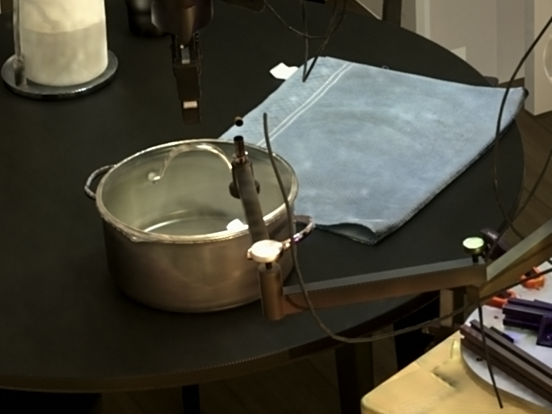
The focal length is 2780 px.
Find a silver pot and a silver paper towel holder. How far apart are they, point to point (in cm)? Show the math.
Silver pot: at (148, 275), depth ≈ 341.3 cm
Silver paper towel holder: at (20, 87), depth ≈ 396.0 cm
Offset across the image ≈ 31.2 cm
Depth offset = 396.0 − 341.3 = 54.7 cm
Total distance = √(offset across the image² + depth offset²) = √(31.2² + 54.7²) = 63.0 cm
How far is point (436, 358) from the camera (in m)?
3.270
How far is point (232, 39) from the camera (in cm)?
407.8
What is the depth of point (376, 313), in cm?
339.8
